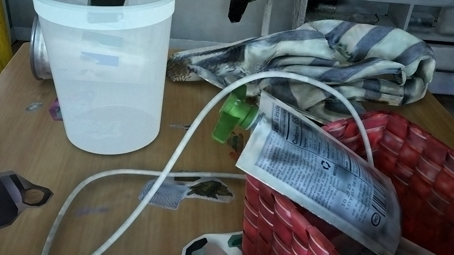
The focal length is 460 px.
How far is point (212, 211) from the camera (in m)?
0.36
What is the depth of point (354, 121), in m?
0.32
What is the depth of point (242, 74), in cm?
51.8
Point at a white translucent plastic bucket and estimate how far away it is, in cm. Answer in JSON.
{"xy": [114, 106], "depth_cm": 37.6}
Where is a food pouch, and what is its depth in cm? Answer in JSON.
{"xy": [278, 160], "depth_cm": 25.4}
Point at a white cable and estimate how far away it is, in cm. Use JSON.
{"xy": [113, 239], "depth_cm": 27.6}
